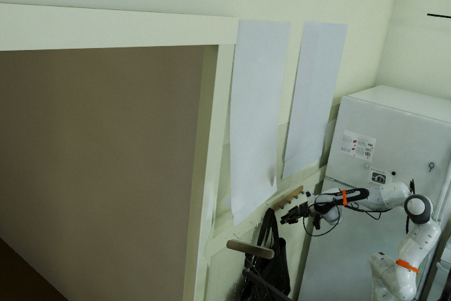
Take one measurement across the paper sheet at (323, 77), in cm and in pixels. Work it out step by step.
True size ≈ 83.1 cm
Edge pixels: (300, 168), (337, 23)
Size in the image = √((337 − 300)² + (168 − 23)²) = 150 px
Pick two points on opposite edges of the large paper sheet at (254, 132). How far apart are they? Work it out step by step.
True size ≈ 82.2 cm
Edge pixels: (247, 216), (264, 21)
Size in the image = √((264 − 247)² + (216 − 21)²) = 196 px
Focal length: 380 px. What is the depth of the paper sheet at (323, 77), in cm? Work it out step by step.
Distance = focal length × true size ÷ size in the image = 380 × 83.1 ÷ 150 = 210.5 cm
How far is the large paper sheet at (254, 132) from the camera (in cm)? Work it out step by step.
Distance = focal length × true size ÷ size in the image = 380 × 82.2 ÷ 196 = 159.4 cm
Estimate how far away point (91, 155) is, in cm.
214.9
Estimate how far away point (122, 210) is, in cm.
208.1
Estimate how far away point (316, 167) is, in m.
2.457
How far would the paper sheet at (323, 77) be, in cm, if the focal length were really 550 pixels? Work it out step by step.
Distance = focal length × true size ÷ size in the image = 550 × 83.1 ÷ 150 = 304.7 cm
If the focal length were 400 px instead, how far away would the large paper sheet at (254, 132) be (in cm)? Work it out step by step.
Distance = focal length × true size ÷ size in the image = 400 × 82.2 ÷ 196 = 167.8 cm
